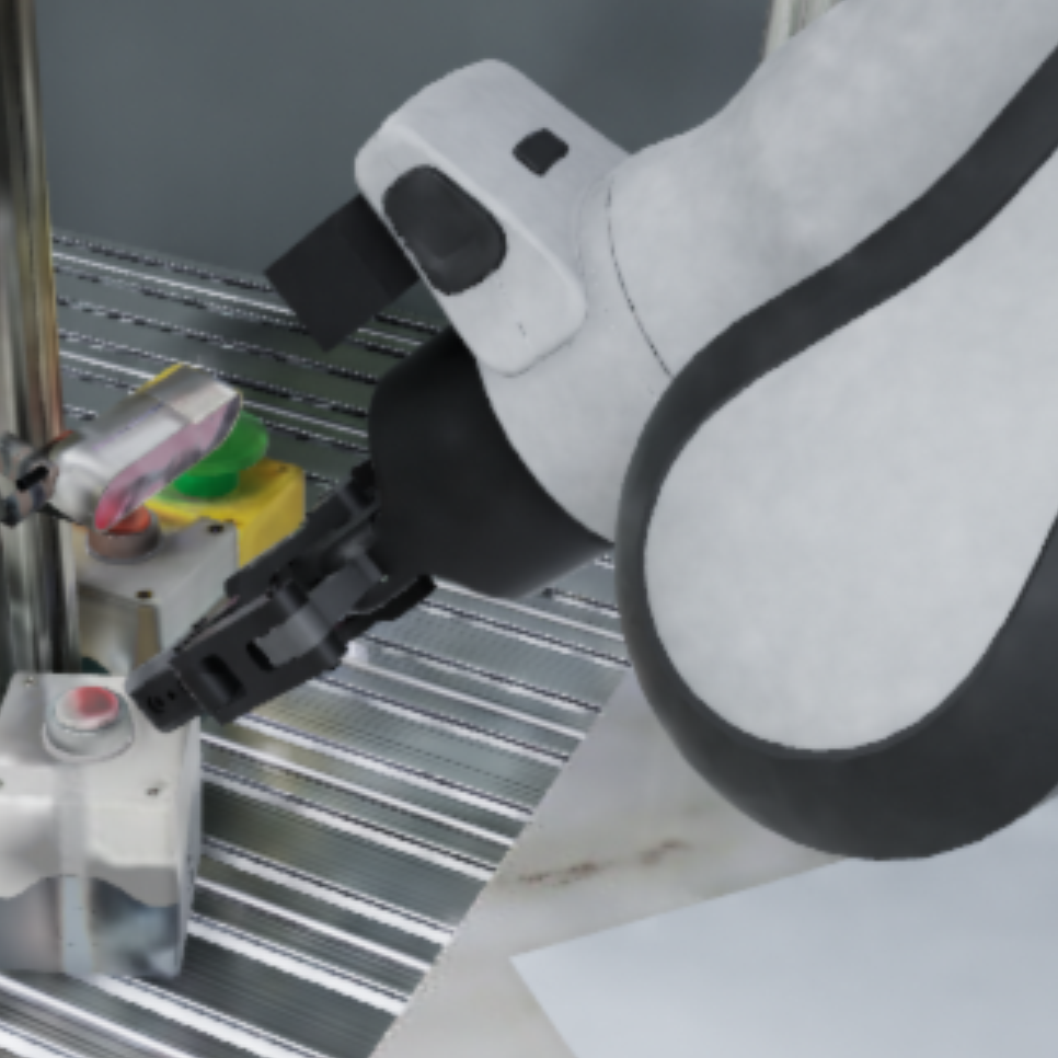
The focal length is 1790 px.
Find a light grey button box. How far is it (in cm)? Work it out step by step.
Pixel: (93, 793)
Edges: (77, 972), (93, 677)
Span in the image = sqrt((93 - 77)^2 + (972 - 677)^2) = 295 px
Actual span ≈ 10.6 cm
Distance from the camera = focal length * actual span / span in the image = 1790 * 10.6 / 295 = 64.3 cm
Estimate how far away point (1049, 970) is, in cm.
66.1
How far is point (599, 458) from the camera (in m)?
0.43
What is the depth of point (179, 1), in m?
1.13
